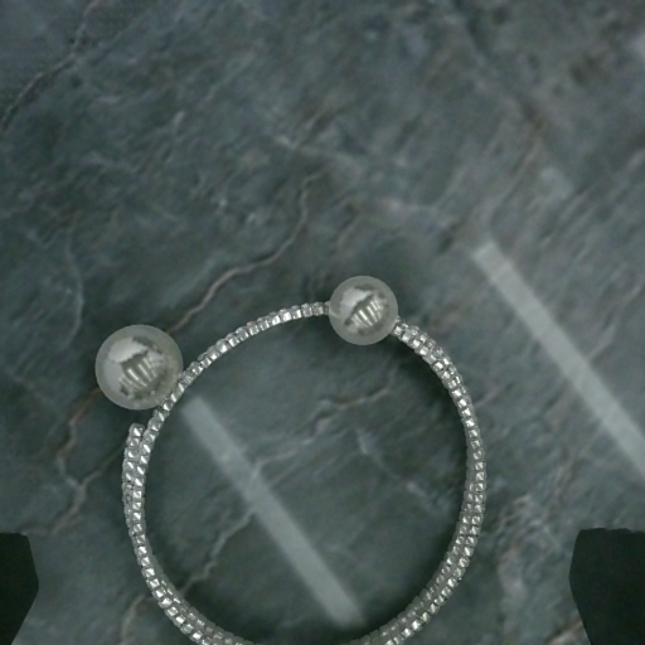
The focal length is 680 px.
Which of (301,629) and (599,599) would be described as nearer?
(599,599)

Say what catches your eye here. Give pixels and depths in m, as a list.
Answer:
- silver bracelet (148, 376): 0.111 m

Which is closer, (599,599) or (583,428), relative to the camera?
(599,599)

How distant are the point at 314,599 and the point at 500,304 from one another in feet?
0.21

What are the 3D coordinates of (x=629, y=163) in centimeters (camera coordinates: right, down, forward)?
(5.7, -3.0, 12.6)

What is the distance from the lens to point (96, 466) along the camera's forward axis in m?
0.12

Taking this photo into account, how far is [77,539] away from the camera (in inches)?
4.92

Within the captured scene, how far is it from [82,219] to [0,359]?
3.0cm

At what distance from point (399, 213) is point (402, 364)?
0.092 ft

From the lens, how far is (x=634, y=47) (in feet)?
0.41

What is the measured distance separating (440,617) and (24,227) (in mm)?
106

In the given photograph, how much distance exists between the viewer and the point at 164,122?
126 mm

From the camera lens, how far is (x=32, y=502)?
0.12 m

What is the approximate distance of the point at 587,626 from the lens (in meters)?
0.10

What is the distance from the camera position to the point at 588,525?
0.410ft

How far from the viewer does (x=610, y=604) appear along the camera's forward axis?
9.3 centimetres

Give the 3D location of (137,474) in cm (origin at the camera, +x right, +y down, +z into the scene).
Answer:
(-3.1, 2.6, 11.5)
